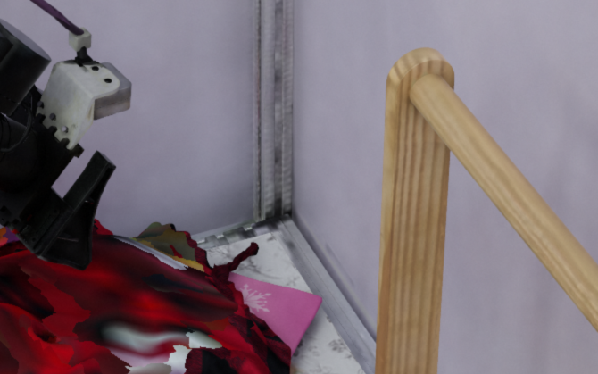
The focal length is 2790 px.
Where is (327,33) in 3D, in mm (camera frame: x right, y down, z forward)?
(26, -140, 2543)

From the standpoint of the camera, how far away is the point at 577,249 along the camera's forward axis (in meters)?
1.830

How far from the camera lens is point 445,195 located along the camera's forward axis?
205.5 cm

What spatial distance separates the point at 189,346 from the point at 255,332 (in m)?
0.107

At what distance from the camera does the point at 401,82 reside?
1964mm

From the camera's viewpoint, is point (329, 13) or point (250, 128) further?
point (250, 128)

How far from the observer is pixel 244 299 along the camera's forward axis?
2610 mm

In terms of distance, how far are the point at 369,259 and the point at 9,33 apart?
1.648ft

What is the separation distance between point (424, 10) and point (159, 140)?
0.455 metres

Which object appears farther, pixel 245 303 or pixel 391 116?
pixel 245 303

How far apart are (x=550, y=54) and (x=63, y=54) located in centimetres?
62.5

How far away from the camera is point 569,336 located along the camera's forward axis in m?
2.201

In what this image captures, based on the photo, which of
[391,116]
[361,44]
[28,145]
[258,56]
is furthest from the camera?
[258,56]

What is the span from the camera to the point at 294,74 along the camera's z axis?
265.9 cm

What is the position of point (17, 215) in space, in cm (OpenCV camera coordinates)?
(-23.4, 2.4, 231.9)

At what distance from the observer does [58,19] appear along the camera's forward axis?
2.302 m

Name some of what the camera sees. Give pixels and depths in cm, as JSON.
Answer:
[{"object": "wooden clothes rack", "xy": [403, 314], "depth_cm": 211.5}]

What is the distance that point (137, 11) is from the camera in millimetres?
2575
